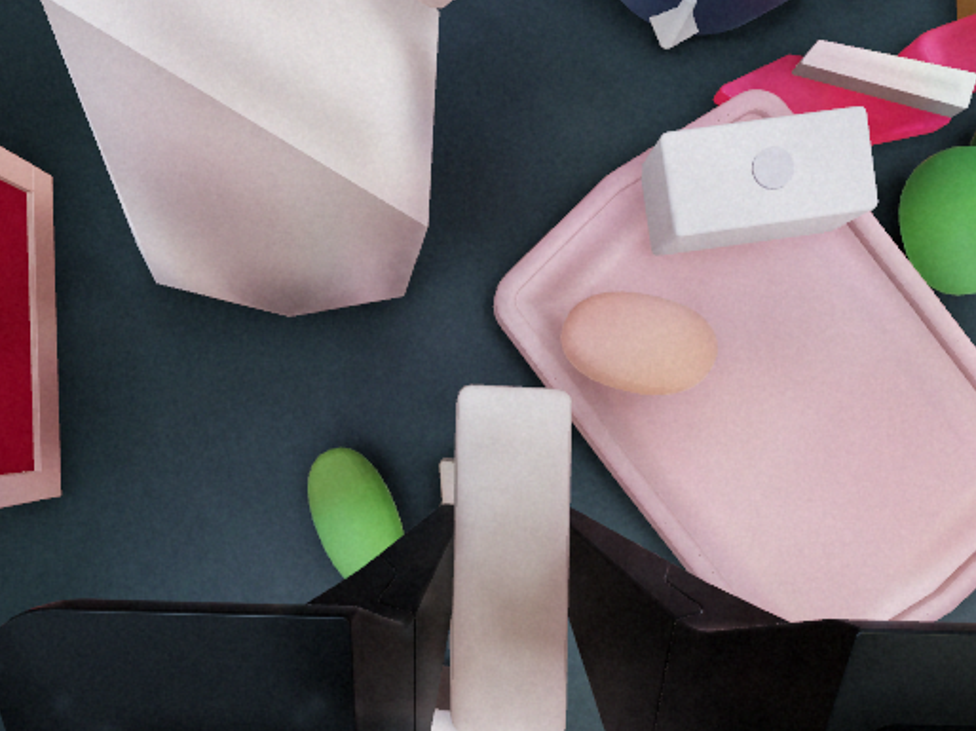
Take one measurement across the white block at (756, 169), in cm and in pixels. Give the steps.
True size ≈ 4.5 cm
Edge pixels: (750, 121), (766, 240)
Apparent size = √((766 - 750)² + (240 - 121)²) = 120 px
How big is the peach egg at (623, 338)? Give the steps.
True size ≈ 5.7 cm
Edge pixels: (564, 324), (715, 362)
Apparent size = √((715 - 564)² + (362 - 324)²) = 156 px
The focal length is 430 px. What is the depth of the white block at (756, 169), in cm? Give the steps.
Distance = focal length × true size / apparent size = 430 × 4.5 / 120 = 16.1 cm
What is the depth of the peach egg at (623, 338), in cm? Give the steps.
Distance = focal length × true size / apparent size = 430 × 5.7 / 156 = 15.7 cm
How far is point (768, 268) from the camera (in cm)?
18.2
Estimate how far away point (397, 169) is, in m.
0.111
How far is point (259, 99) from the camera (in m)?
0.085
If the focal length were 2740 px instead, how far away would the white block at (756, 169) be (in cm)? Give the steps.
Distance = focal length × true size / apparent size = 2740 × 4.5 / 120 = 102.8 cm
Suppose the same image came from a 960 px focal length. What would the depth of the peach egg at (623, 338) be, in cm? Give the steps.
Distance = focal length × true size / apparent size = 960 × 5.7 / 156 = 35.1 cm
